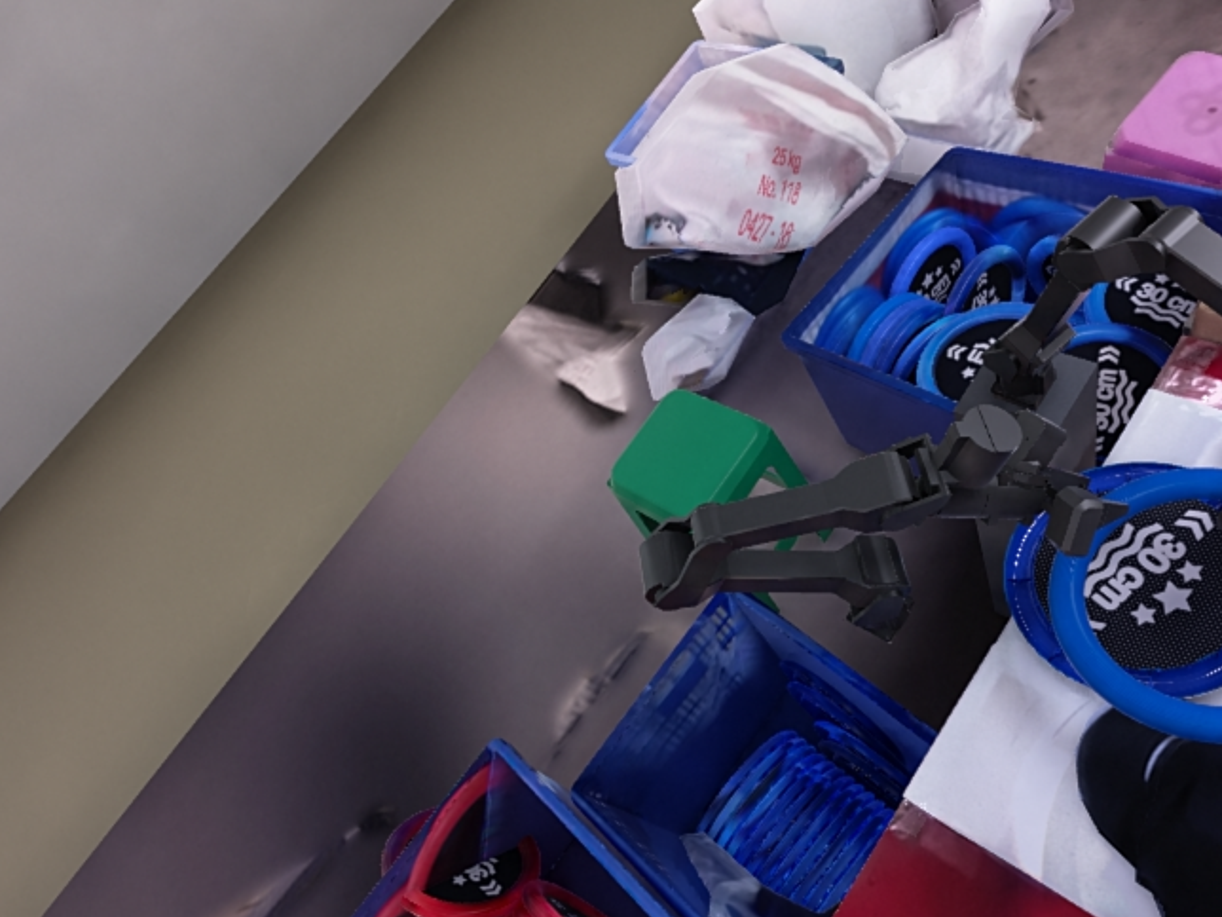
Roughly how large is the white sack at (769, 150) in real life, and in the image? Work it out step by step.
Real size ≈ 50.8 cm
Edges: (693, 248), (833, 70)
Size in pixels = sqrt((833 - 693)^2 + (248 - 70)^2) = 226 px
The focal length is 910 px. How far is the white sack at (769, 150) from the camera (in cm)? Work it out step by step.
Depth = focal length * real size / size in pixels = 910 * 50.8 / 226 = 204.5 cm
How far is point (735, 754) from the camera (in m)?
1.920
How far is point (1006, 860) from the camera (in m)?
0.996
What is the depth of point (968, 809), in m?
1.033
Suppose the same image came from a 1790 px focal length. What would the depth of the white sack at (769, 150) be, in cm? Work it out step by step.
Depth = focal length * real size / size in pixels = 1790 * 50.8 / 226 = 402.4 cm
